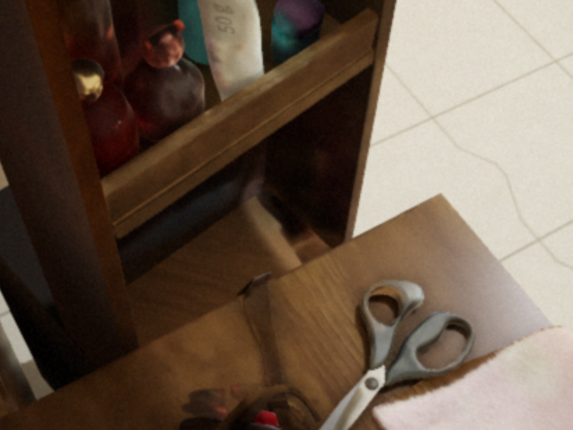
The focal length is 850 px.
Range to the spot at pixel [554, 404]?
The camera is separated from the spot at pixel [554, 404] by 23.0 inches.
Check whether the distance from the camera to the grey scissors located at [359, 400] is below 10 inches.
No
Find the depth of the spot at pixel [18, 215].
The estimated depth of the spot at pixel [18, 215] from the camera is 39.0 inches.
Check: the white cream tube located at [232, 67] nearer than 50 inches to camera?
Yes
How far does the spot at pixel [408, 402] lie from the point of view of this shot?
The spot at pixel [408, 402] sits 22.9 inches from the camera.
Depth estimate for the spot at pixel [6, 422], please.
The estimated depth of the spot at pixel [6, 422] from the camera is 22.3 inches.
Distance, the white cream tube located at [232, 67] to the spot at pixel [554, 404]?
distance from the white cream tube located at [232, 67] to the spot at pixel [554, 404] is roughly 12.9 inches
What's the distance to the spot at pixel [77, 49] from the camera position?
The spot at pixel [77, 49] appears at a camera distance of 22.6 inches.
